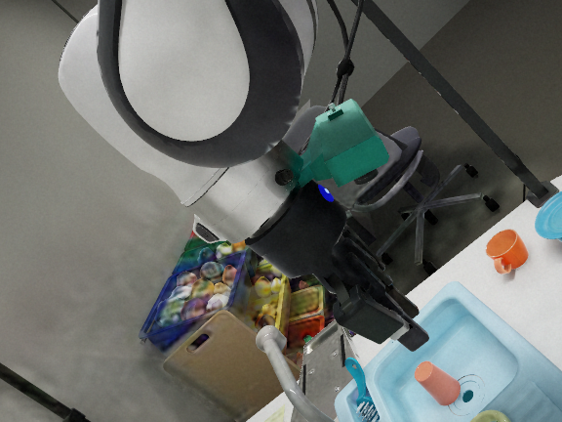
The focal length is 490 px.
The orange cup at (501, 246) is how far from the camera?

32.2 inches

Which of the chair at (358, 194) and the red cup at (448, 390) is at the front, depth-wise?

the red cup

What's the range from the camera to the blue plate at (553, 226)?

28.3 inches

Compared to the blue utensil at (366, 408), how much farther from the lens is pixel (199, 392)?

33.9 inches

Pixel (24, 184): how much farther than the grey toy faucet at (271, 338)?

43.4 inches

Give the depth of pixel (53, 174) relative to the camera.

73.7 inches

